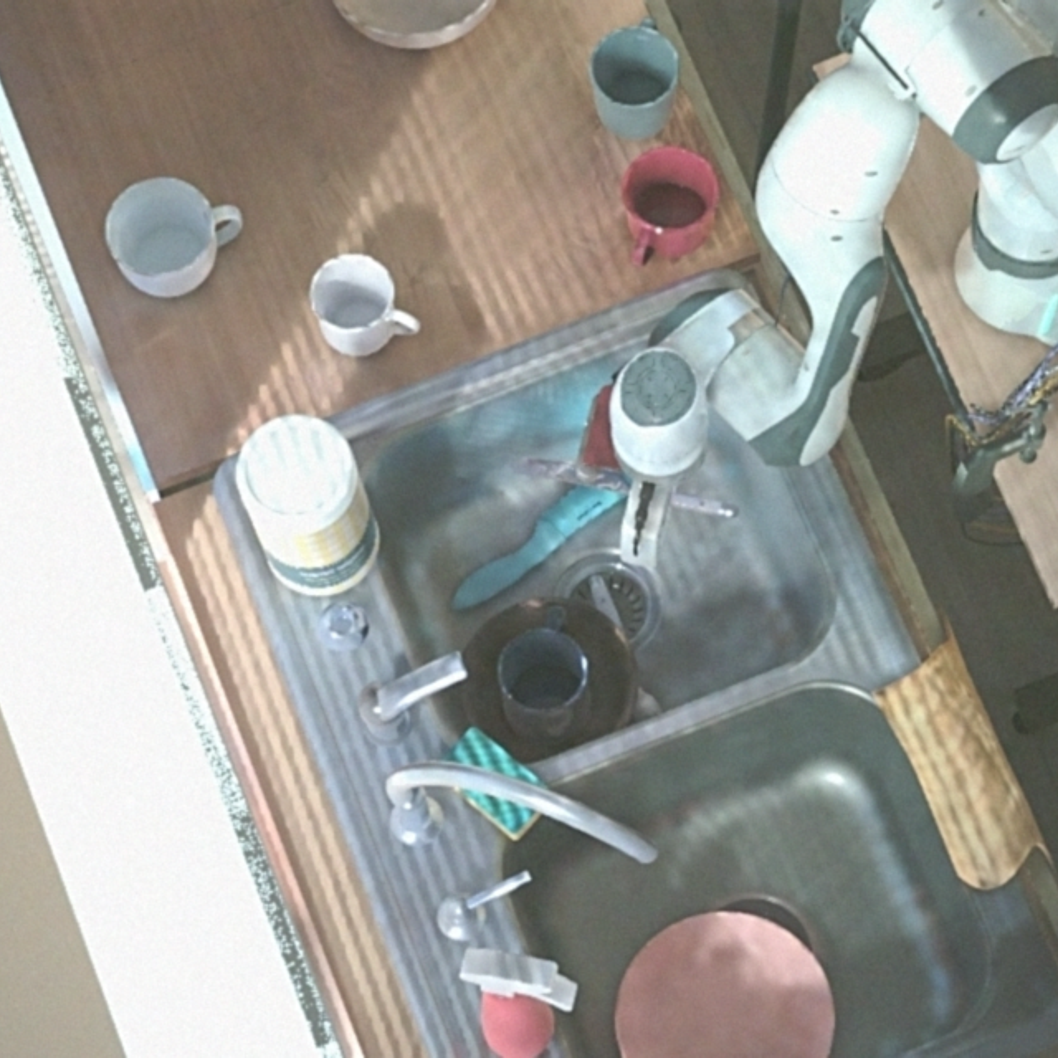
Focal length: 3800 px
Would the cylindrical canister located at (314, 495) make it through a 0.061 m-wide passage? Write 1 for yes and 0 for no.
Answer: 0
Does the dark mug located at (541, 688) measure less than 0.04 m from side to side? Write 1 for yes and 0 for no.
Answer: 0
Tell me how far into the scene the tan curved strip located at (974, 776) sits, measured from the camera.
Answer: 3.50 m.
